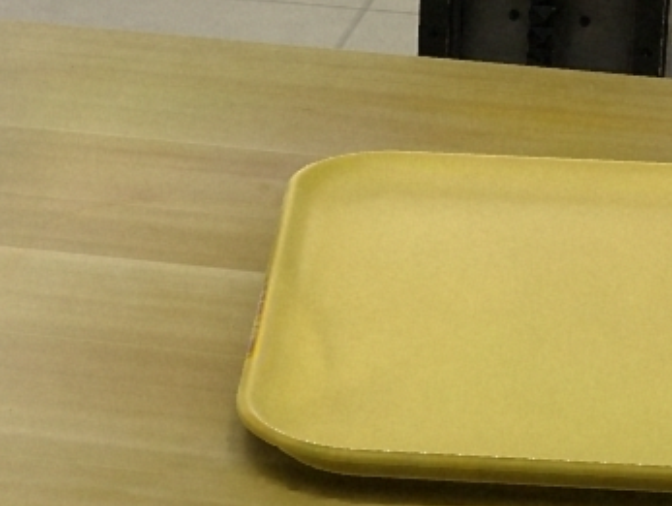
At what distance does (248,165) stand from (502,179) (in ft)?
0.383

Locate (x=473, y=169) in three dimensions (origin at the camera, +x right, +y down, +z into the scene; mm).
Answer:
(59, -36, 1471)

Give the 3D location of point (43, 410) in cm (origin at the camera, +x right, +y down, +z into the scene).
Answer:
(-10.9, 5.8, 126.6)

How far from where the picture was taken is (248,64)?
1.633 m

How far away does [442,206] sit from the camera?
1457mm

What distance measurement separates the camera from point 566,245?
1.420 metres

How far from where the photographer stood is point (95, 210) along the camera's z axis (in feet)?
4.771

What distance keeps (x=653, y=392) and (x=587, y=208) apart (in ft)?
0.618

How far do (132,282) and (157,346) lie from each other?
0.213 feet

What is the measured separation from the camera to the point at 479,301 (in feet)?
4.469

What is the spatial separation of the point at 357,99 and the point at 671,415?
36.8cm

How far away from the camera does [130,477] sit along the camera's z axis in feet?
3.987

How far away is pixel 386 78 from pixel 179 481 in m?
0.445

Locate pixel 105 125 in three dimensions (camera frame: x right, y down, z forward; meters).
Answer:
(-0.105, -0.058, 1.552)

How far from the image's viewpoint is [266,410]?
1.249 meters

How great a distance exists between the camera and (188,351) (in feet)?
4.327

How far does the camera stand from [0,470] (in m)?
1.218
